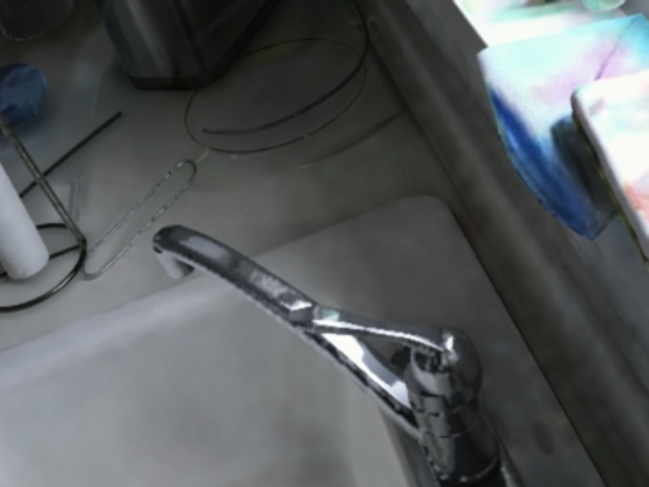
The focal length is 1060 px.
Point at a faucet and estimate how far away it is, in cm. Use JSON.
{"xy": [435, 365], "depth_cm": 65.6}
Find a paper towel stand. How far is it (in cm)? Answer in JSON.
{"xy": [81, 239], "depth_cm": 109.6}
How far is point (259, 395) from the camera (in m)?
1.005
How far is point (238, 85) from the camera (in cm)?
123.4
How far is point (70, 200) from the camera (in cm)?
116.5
